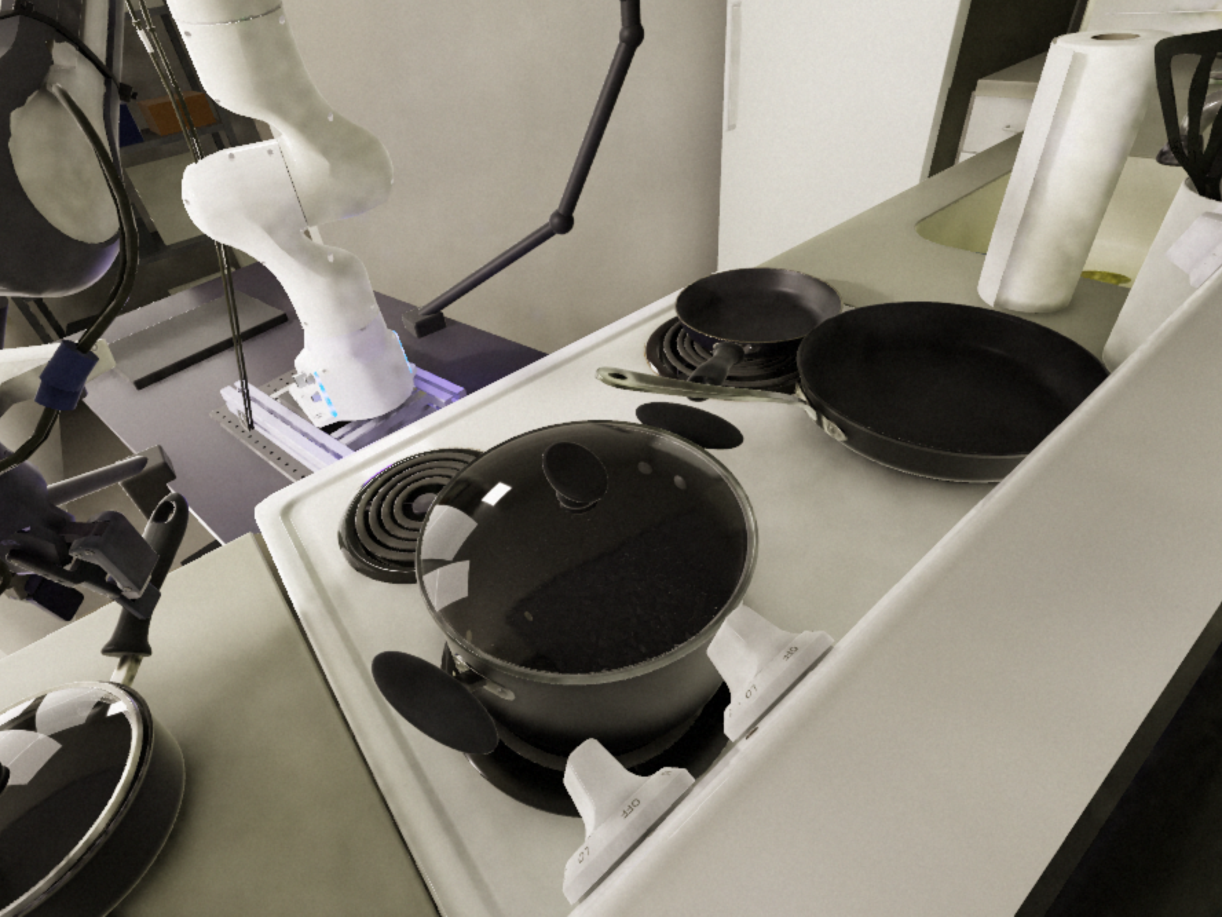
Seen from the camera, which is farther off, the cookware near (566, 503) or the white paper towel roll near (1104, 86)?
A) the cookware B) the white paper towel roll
B
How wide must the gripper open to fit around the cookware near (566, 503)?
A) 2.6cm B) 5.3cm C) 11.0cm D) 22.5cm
D
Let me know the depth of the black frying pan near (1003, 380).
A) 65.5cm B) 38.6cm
A
